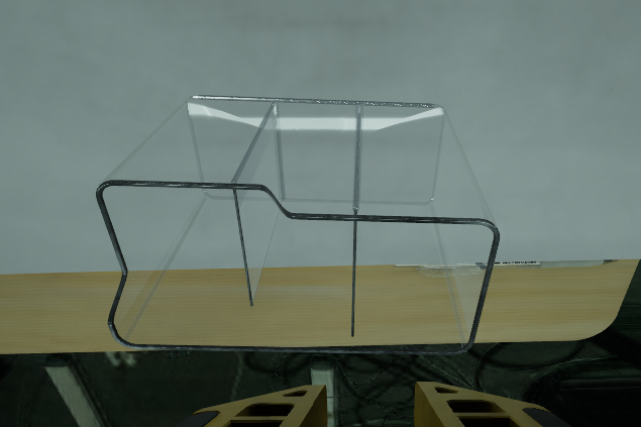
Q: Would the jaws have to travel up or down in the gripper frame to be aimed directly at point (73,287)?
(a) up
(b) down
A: (b) down
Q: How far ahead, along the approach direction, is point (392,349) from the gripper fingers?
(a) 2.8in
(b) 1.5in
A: (b) 1.5in
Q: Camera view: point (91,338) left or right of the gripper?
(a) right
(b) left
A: (b) left
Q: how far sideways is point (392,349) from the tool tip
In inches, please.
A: right by 0.3in
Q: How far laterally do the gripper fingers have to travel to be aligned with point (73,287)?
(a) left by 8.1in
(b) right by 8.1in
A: (a) left by 8.1in
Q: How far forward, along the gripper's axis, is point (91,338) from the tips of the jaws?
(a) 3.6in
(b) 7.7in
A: (b) 7.7in
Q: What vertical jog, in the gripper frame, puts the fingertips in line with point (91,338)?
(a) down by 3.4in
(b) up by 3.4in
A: (a) down by 3.4in
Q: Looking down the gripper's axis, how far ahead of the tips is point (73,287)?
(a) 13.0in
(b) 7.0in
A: (b) 7.0in
